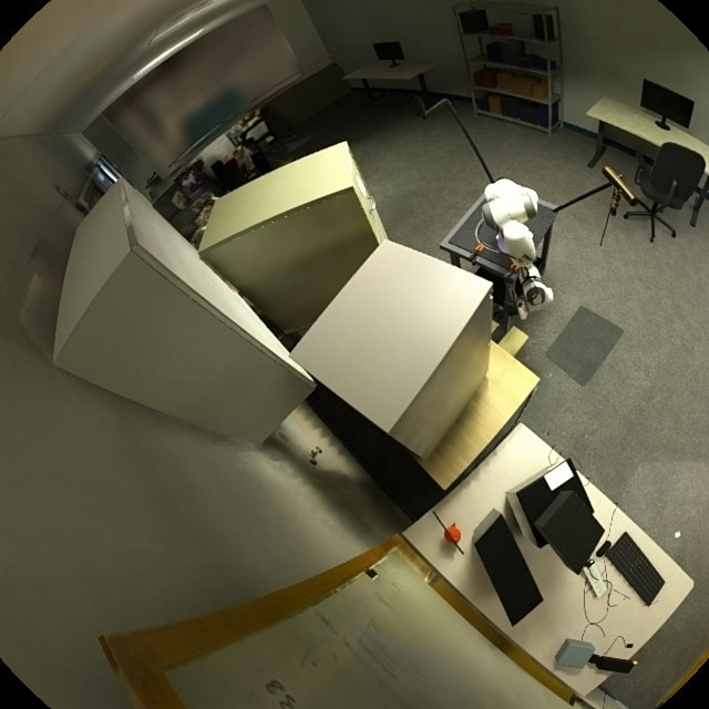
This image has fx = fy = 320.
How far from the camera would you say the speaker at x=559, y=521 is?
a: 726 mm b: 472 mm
a
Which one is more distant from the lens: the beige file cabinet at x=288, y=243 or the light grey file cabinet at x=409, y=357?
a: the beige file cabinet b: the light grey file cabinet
a
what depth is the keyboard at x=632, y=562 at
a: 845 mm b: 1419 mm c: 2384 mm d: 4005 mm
a
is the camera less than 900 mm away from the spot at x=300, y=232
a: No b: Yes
a
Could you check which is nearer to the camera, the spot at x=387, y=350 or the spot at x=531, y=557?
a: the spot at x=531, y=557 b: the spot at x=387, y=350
b
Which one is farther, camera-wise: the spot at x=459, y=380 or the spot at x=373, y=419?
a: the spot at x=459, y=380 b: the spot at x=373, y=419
a
